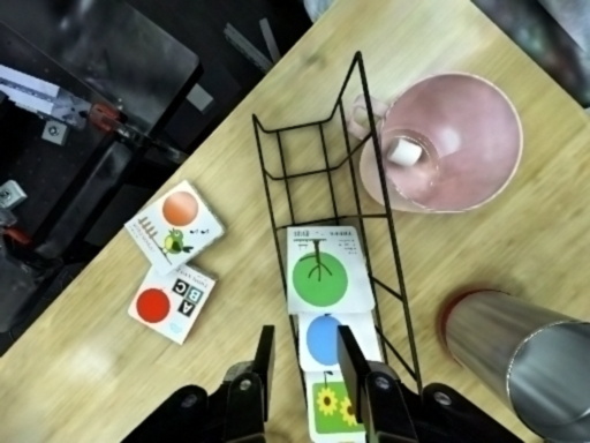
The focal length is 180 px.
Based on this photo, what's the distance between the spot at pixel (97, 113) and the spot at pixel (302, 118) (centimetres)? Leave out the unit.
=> 31.4
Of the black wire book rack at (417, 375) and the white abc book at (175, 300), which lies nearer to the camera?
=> black wire book rack
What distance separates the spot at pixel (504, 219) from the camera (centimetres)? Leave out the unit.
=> 24.8
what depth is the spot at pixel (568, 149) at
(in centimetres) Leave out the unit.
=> 24.4
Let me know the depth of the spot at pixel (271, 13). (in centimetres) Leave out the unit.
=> 99.8
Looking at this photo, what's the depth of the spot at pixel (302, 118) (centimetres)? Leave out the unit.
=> 25.4
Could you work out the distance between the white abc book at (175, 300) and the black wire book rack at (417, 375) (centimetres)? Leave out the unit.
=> 28.3
